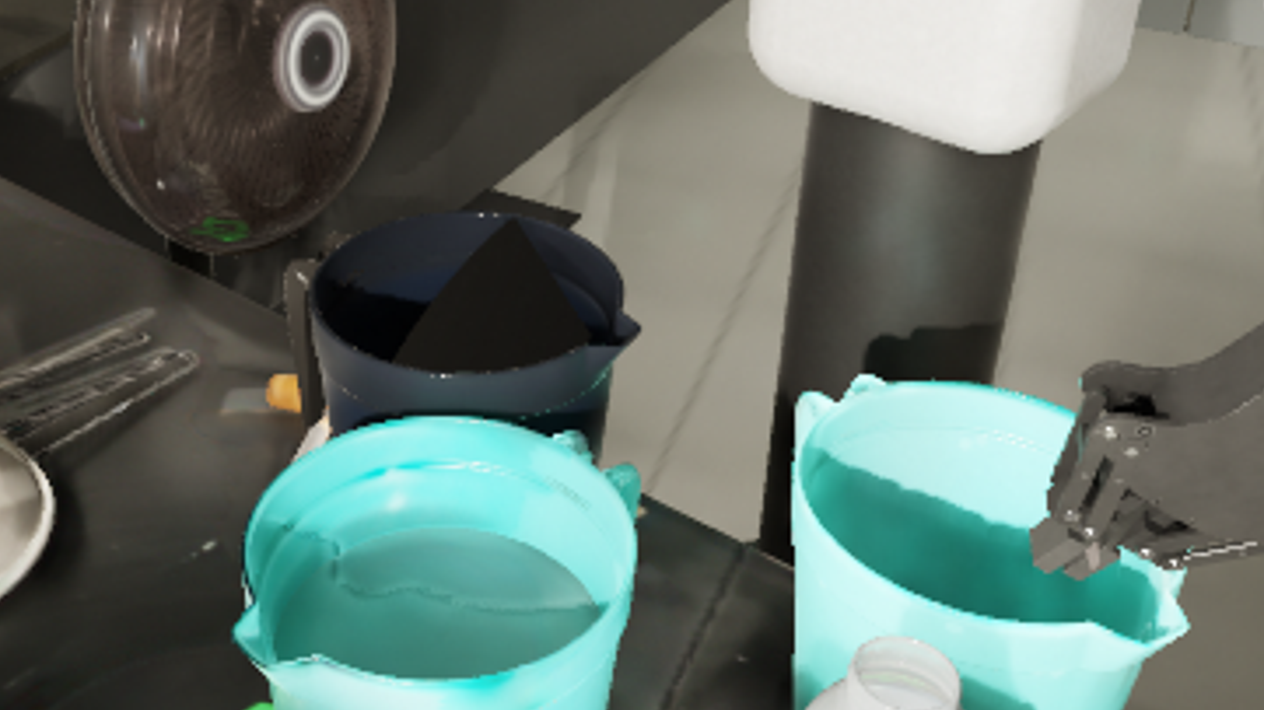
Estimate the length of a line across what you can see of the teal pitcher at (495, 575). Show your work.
Physical size ≈ 15.6 cm
Edge pixels: (242, 575), (633, 575)
Size in the image = 633 - 242 = 391 px
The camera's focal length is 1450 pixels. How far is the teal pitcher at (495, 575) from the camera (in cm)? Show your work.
Distance from the camera = focal length · physical size / size in the image = 1450 · 15.6 / 391 = 57.9 cm
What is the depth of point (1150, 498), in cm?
46.2
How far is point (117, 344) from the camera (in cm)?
99.4
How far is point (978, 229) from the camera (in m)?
0.798
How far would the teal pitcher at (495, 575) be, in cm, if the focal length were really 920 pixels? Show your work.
Distance from the camera = focal length · physical size / size in the image = 920 · 15.6 / 391 = 36.7 cm
